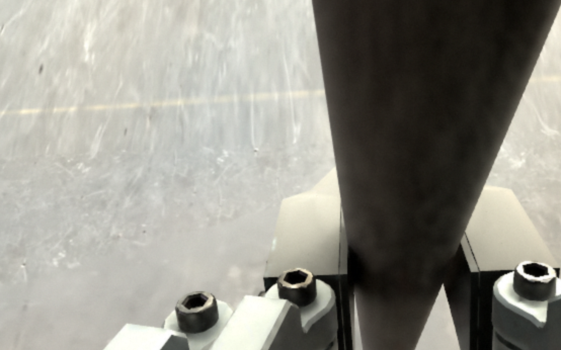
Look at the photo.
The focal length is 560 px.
Q1. Does the surface at [458, 71] lie beyond 7 centimeters of the camera? Return a boolean.
A1. false

Q2. How much farther from the camera is the surface at [422, 305] than the surface at [324, 264], in cm? Answer in a sentence.
A2. The surface at [422, 305] is 2.3 centimeters farther back.

Q3. Along the viewing direction, how far away is the surface at [377, 267], in cm? Answer in a sentence.
A3. That's 8.4 centimeters.

Q4. Is it the surface at [334, 243] or the surface at [324, 179] that's closer to the camera? Answer in a sentence.
A4. That's the surface at [334, 243].

Q5. How far away does the surface at [327, 200] sit from the point where this was shot, in cm? Tell me briefly.
A5. Looks like 10.4 centimeters.

